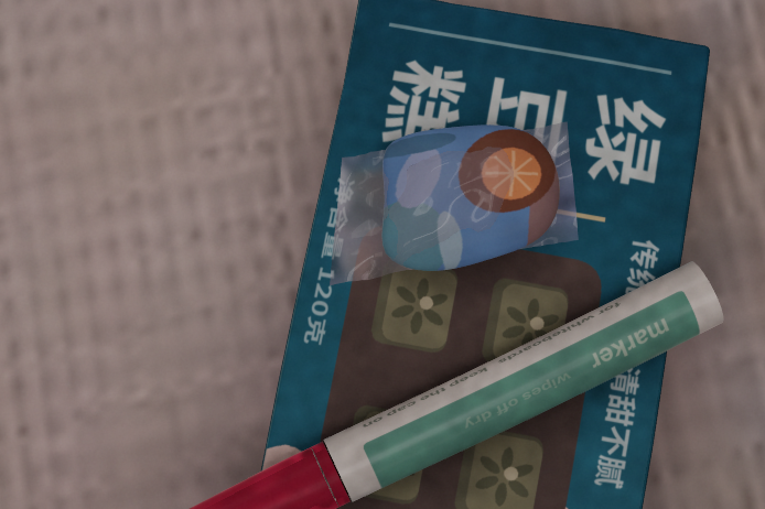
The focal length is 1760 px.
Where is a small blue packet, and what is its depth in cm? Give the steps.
Pixel: (482, 191)
Endpoints: (337, 213), (573, 181)
Size in the image = sqrt((573 - 337)^2 + (213 - 181)^2) = 238 px
True size ≈ 6.1 cm
Distance from the camera = focal length * true size / size in the image = 1760 * 6.1 / 238 = 45.1 cm
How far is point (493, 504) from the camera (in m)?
0.430
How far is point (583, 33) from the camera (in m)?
0.464
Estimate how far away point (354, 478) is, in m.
0.419
